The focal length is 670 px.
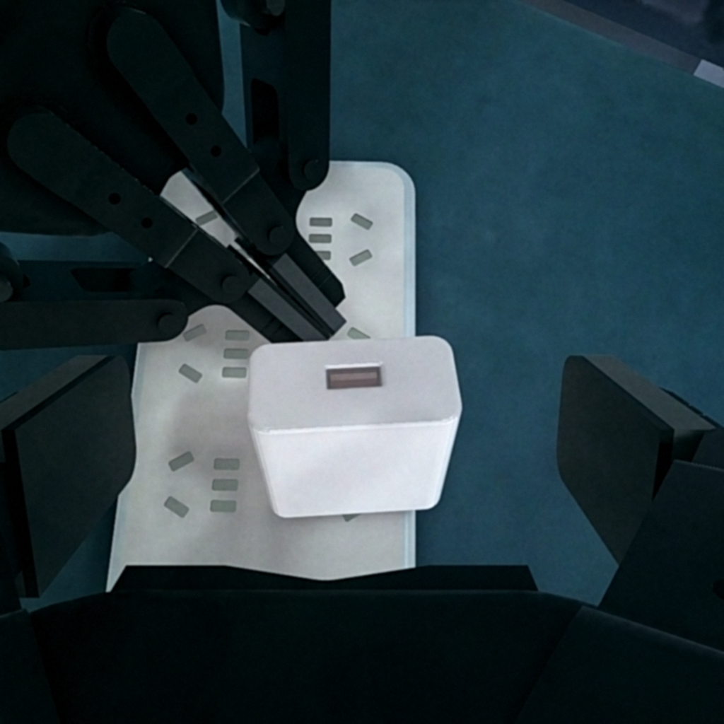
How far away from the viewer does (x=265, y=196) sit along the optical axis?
0.169 meters

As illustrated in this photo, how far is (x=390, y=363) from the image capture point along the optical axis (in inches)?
6.46

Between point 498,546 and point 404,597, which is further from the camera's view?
point 498,546

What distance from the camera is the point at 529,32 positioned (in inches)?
11.66

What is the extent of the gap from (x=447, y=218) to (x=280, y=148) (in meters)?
0.114

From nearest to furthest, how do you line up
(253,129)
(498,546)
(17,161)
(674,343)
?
(17,161)
(253,129)
(498,546)
(674,343)

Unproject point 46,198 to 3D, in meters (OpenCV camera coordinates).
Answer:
(-0.066, -0.034, 0.141)

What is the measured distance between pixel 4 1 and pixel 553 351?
0.651 ft

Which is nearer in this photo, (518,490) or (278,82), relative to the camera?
(278,82)

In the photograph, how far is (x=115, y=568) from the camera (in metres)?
0.201

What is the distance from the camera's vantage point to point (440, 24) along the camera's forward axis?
297 millimetres

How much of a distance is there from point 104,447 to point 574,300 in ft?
0.655

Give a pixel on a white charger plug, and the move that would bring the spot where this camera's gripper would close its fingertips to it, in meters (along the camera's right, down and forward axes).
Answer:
(398,451), offset (0.012, 0.014, 0.048)

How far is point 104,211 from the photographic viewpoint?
0.143m

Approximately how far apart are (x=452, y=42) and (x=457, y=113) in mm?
37

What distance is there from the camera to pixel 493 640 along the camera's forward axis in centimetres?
4.2

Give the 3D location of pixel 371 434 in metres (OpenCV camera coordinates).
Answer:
(0.002, 0.017, 0.157)

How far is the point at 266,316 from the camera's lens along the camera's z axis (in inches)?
7.64
